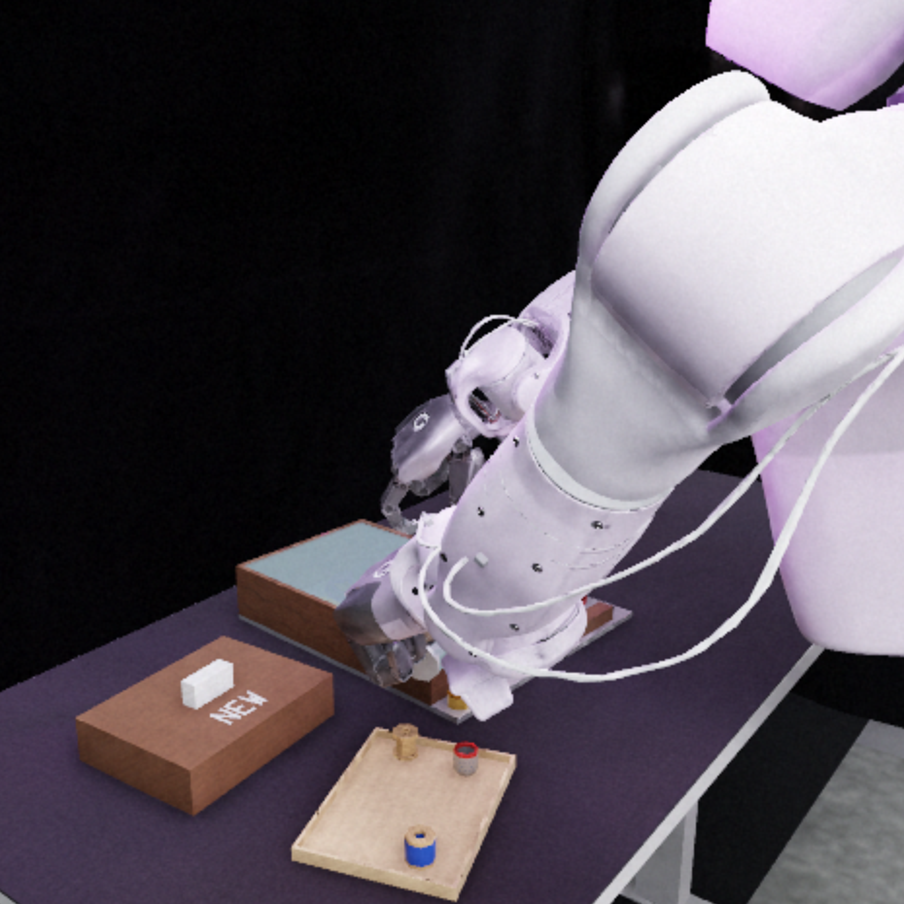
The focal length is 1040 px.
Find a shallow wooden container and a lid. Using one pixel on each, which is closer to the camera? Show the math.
Shallow wooden container: pixel (364, 823), depth ≈ 78.6 cm
Lid: pixel (208, 712), depth ≈ 86.9 cm
Comparison: 78.6 < 86.9
Answer: shallow wooden container
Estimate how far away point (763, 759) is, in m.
2.098
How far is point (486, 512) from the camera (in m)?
0.545
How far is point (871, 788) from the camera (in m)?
2.007
